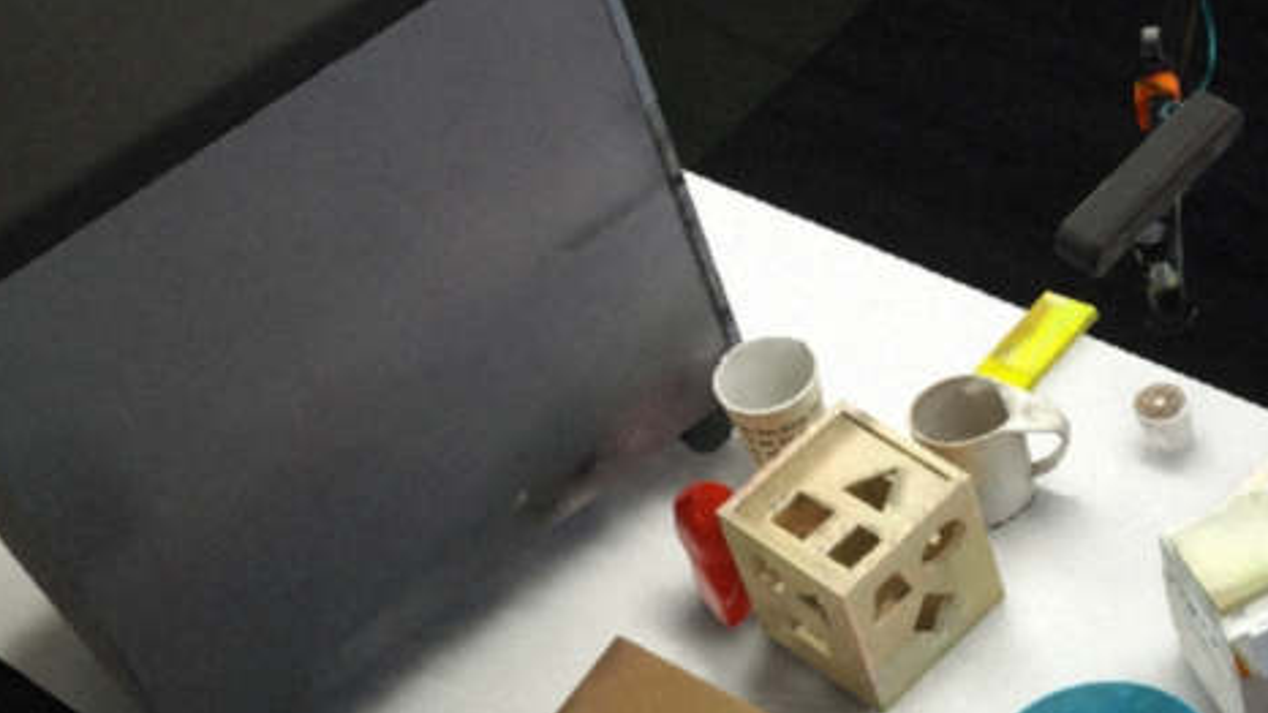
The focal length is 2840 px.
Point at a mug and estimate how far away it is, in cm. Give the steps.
Position in the image: (945, 412)
Opposite edges: (948, 378), (1036, 486)
Apparent size = √((1036 - 948)² + (486 - 378)²) = 139 px
Physical size ≈ 11.4 cm
Depth = focal length · physical size / apparent size = 2840 · 11.4 / 139 = 232.9 cm
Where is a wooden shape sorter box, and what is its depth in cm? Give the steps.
Position in the image: (861, 646)
Opposite edges: (772, 459), (957, 644)
Apparent size = √((957 - 772)² + (644 - 459)²) = 262 px
Physical size ≈ 20.2 cm
Depth = focal length · physical size / apparent size = 2840 · 20.2 / 262 = 219.0 cm
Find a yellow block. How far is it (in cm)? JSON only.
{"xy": [1051, 341], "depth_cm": 238.8}
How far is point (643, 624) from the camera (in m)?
2.302
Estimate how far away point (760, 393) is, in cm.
234.9
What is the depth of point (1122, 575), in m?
2.210
